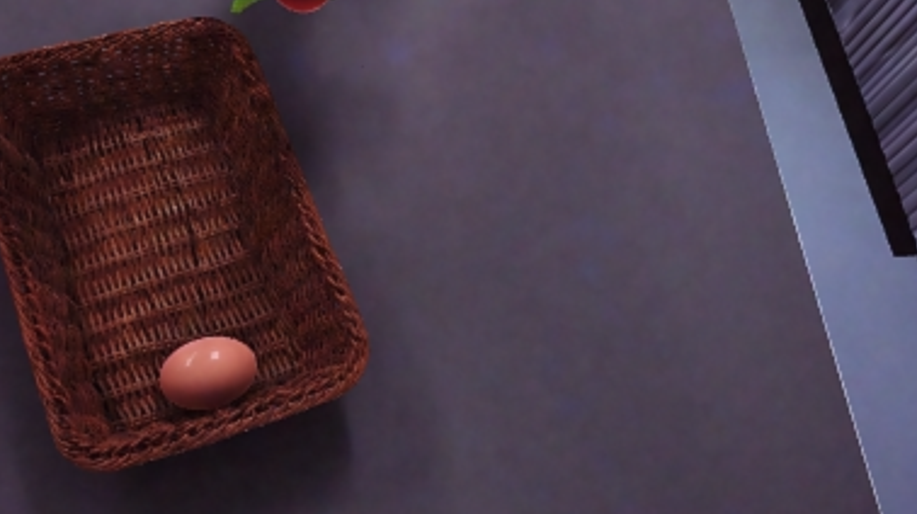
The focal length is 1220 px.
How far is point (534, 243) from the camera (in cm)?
90.7
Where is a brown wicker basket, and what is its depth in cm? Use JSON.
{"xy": [345, 357], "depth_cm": 76.6}
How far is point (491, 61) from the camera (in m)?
0.990
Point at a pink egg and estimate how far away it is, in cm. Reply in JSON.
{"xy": [183, 381], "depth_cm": 74.0}
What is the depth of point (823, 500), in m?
0.850
